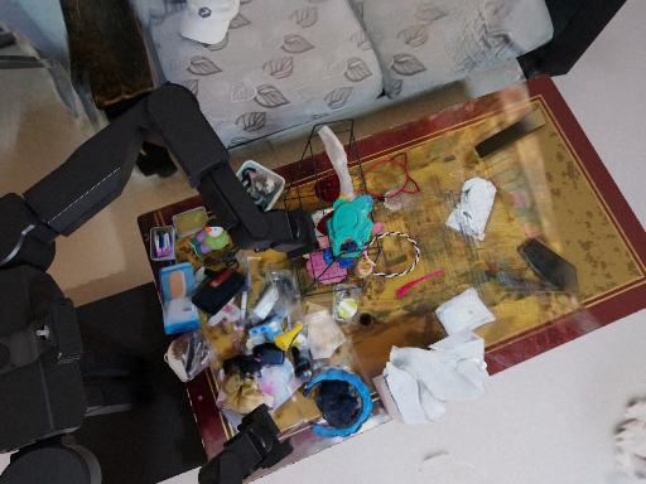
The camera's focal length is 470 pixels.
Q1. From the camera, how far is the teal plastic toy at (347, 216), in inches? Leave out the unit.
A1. 37.1

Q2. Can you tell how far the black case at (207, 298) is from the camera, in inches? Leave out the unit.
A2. 48.2

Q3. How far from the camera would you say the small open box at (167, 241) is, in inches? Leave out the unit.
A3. 53.1

